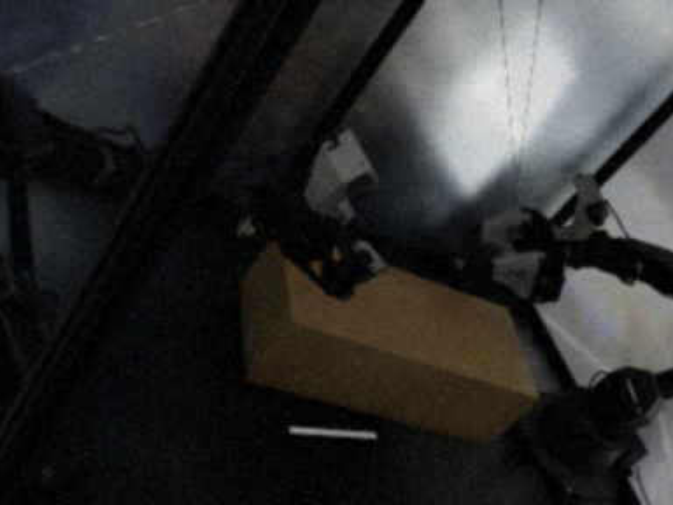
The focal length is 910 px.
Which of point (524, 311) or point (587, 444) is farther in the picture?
point (524, 311)

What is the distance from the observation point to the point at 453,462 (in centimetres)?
134.5

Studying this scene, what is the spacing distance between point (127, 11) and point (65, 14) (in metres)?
0.077

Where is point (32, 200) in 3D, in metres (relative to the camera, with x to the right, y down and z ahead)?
(-0.416, -0.071, 1.248)

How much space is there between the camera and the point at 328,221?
3.122ft

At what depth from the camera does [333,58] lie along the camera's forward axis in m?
1.340

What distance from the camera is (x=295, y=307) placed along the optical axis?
3.880 feet

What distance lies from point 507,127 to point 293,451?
69.5cm

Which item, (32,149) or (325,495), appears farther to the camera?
(325,495)

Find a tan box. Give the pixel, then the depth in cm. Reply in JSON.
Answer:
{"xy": [447, 362], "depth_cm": 128.3}

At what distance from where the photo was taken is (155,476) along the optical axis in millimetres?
1047

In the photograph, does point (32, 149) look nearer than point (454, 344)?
Yes

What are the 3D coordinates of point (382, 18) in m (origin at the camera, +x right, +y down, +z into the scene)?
(0.067, -0.338, 1.311)

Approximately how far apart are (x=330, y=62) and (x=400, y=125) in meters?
0.193

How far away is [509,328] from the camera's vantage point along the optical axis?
4.708 ft

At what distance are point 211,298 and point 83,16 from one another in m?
0.419

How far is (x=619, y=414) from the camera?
1381 mm

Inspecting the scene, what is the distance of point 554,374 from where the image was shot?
5.474 ft
